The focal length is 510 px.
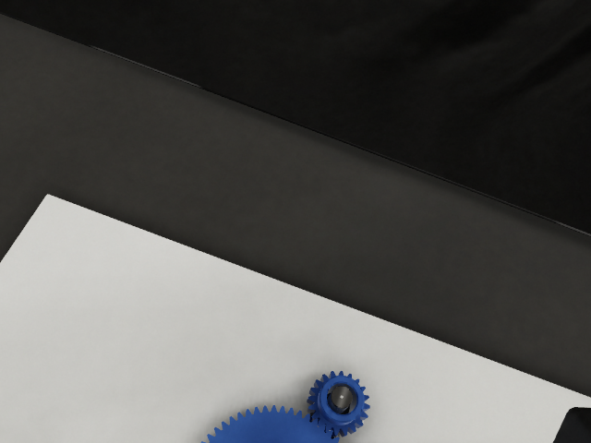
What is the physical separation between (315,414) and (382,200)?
0.342 feet

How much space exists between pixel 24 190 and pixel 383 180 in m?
0.172

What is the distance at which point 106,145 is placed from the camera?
25.3 cm

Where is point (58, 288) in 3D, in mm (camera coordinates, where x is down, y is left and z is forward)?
(28, 100, 213)

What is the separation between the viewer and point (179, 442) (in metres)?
0.189

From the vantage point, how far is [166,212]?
0.238 metres

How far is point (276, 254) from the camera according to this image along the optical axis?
0.755 feet

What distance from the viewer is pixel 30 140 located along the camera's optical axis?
253mm

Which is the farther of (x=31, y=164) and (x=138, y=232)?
(x=31, y=164)

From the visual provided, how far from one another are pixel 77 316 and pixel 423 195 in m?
0.163

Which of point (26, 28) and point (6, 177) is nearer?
point (6, 177)

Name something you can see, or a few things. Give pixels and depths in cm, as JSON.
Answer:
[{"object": "small blue gear", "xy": [355, 421], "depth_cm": 18.5}]

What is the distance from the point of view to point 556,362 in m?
0.213

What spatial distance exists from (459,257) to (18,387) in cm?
19.0

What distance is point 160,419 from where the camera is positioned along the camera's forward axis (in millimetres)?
192

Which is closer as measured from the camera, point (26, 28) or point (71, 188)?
point (71, 188)

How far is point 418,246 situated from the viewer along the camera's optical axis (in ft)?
0.767

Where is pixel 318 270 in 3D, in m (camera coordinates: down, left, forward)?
(0.022, -0.010, 0.227)
